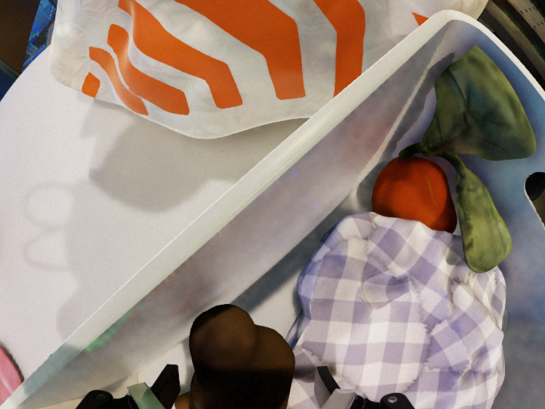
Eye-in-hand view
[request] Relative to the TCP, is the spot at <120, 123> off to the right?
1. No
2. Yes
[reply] 1.
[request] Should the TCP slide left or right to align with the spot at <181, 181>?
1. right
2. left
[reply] 2.
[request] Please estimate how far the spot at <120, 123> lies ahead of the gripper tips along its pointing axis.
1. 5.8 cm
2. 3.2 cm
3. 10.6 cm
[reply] 3.
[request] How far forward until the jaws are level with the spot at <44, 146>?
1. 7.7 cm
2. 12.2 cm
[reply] 2.
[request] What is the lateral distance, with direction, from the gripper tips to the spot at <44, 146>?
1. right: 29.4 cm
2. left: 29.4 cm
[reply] 2.
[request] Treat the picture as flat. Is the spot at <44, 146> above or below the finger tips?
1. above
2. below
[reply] 1.
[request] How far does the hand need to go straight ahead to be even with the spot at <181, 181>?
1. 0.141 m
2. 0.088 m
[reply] 2.
